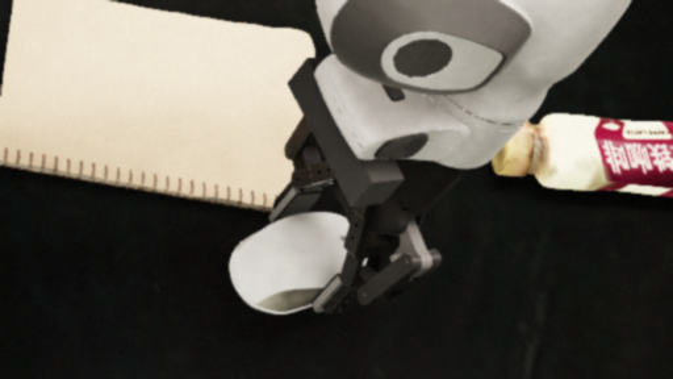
[request] distance camera the latte bottle near (639,167)
[reply] Maybe 1.52 metres.
[request] farther from camera: pixel (502,121) or pixel (571,182)?
[reply] Pixel (571,182).
[request] I'd like to know the distance between pixel (253,266) and the latte bottle near (639,167).
[reply] Roughly 0.32 metres.
[request] What is the depth separation between pixel (380,94) and pixel (111,23), the farther of the two?
[reply] I'd say 0.29 metres.
